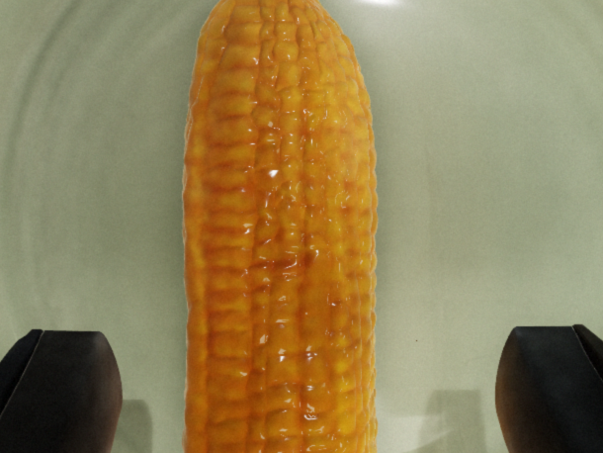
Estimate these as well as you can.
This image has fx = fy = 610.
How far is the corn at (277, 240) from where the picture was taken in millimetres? 112 mm
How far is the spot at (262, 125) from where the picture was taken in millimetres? 113 mm
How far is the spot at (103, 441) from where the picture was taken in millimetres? 94 mm
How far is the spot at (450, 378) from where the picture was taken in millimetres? 149 mm
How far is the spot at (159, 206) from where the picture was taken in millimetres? 150 mm
